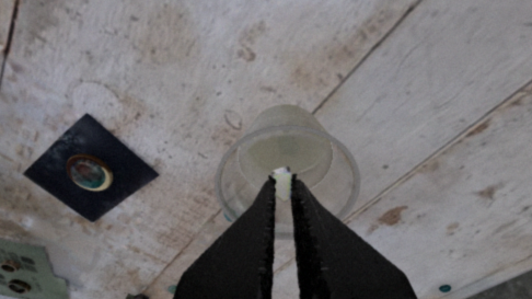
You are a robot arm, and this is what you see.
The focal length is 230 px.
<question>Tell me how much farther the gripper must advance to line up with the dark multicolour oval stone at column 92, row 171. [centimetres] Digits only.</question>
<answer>6.5</answer>
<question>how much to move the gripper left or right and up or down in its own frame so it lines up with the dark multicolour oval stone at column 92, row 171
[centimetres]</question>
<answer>left: 17.0 / down: 4.2</answer>
